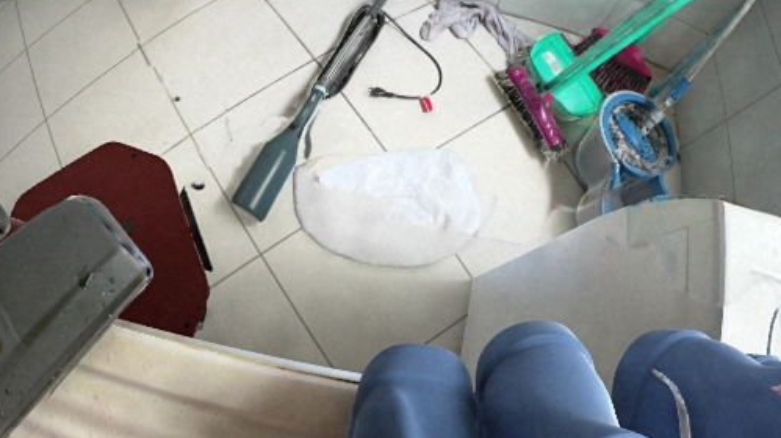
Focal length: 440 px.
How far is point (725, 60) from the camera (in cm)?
88.6
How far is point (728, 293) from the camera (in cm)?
23.9
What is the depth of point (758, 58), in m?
0.74
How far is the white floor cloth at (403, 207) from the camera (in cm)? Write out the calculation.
Real size ≈ 47.5 cm
Endpoints: (295, 216), (478, 202)
Size in pixels = √((478 - 295)² + (216 - 202)²) = 184 px
Depth = focal length · real size / size in pixels = 440 · 47.5 / 184 = 113.6 cm
